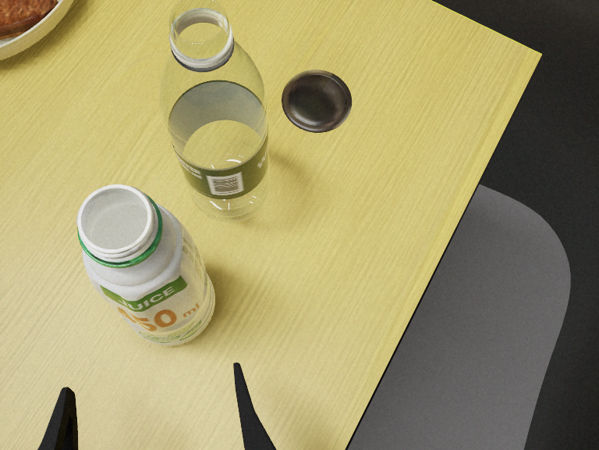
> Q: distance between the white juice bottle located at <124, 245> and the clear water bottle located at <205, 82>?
13.9cm
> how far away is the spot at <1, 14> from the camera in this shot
53.6cm
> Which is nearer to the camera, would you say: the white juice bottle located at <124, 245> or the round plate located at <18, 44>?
the white juice bottle
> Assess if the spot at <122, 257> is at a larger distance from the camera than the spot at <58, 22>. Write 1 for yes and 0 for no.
0
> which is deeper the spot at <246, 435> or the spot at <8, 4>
the spot at <8, 4>
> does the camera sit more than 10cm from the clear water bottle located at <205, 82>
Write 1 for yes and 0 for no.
1
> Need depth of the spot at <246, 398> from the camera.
32.6cm
